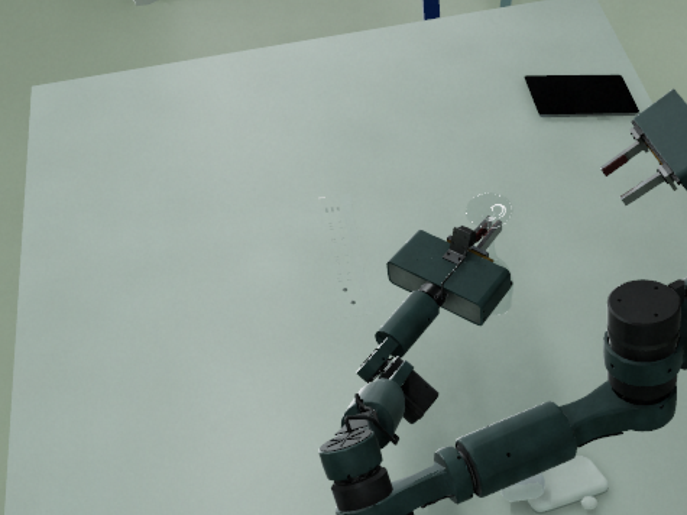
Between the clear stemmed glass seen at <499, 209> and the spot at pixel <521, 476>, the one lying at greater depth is the clear stemmed glass seen at <499, 209>.
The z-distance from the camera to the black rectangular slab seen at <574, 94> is 2.08 meters.
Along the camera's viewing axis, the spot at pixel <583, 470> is 1.45 meters out.
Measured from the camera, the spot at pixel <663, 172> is 1.50 meters away.
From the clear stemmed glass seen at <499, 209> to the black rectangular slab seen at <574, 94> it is 0.69 meters.
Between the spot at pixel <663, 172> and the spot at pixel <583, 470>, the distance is 0.43 meters.
